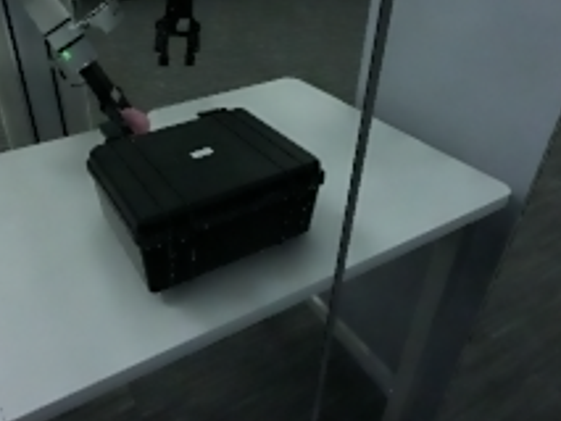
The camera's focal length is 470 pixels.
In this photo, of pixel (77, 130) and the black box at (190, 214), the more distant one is pixel (77, 130).
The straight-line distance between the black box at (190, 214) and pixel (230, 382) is 93.6 cm.
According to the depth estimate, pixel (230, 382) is 134.7 cm from the camera.
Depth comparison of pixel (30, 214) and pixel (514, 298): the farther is pixel (514, 298).
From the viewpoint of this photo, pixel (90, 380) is 49.3 cm away.
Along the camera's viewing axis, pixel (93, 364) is 50.8 cm out.
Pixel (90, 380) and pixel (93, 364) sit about 1.9 cm from each other.
